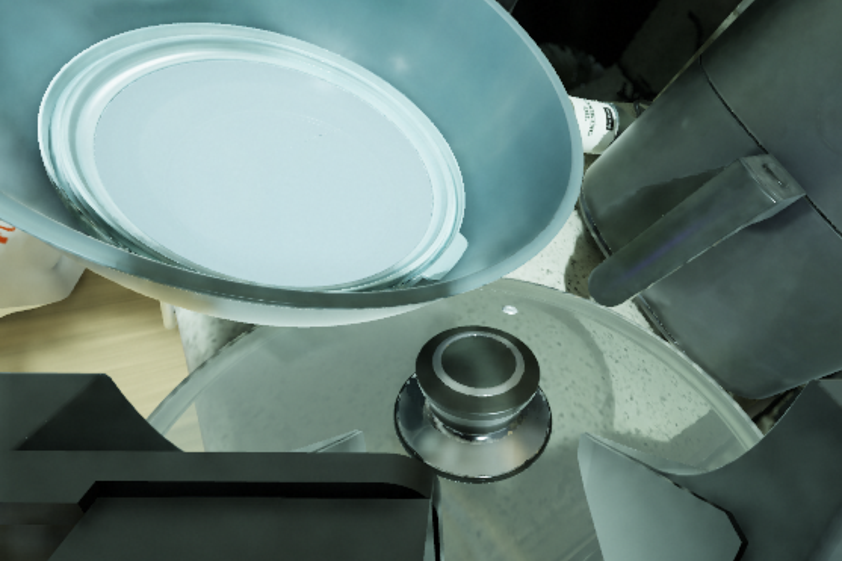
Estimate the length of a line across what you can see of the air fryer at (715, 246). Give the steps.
Actual size ≈ 23.4 cm
Edge pixels: (613, 143), (837, 370)
Apparent size = sqrt((837 - 613)^2 + (370 - 143)^2) = 319 px
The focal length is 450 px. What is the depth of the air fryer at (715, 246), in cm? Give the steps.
Distance = focal length * actual size / apparent size = 450 * 23.4 / 319 = 33.0 cm
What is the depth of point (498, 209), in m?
0.289
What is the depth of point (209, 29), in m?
0.294
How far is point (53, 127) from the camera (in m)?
0.211
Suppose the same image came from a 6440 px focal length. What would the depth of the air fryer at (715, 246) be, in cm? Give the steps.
Distance = focal length * actual size / apparent size = 6440 * 23.4 / 319 = 472.4 cm
